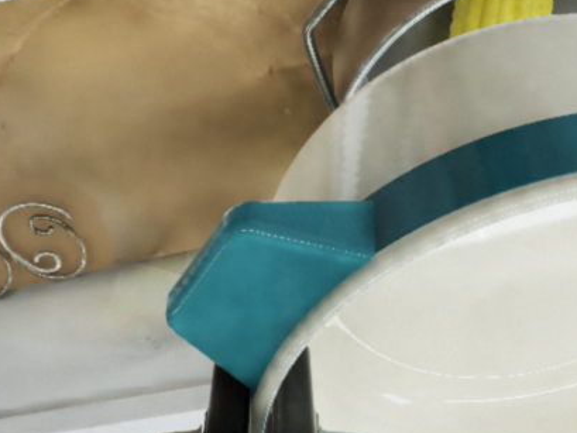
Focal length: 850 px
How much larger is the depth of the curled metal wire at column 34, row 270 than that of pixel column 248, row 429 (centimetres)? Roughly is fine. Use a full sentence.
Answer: The distance from the camera to the curled metal wire at column 34, row 270 minus the distance to pixel column 248, row 429 comes out to 23 cm.
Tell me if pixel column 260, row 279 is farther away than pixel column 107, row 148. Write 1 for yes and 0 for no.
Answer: 0
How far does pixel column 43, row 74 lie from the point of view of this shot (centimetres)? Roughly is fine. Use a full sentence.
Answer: From the lens, pixel column 43, row 74 is about 31 cm away.
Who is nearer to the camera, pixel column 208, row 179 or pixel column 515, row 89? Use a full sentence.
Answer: Of pixel column 208, row 179 and pixel column 515, row 89, the one in front from the camera's view is pixel column 515, row 89.
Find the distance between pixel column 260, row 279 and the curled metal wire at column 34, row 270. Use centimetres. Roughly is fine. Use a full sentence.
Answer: Measured in 3D, the distance from pixel column 260, row 279 to the curled metal wire at column 34, row 270 is 26 cm.
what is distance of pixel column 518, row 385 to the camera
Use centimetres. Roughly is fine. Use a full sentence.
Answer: Judging by eye, pixel column 518, row 385 is 23 cm from the camera.
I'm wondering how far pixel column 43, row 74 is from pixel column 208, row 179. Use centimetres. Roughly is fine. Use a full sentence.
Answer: The real-world distance between pixel column 208, row 179 and pixel column 43, row 74 is approximately 8 cm.
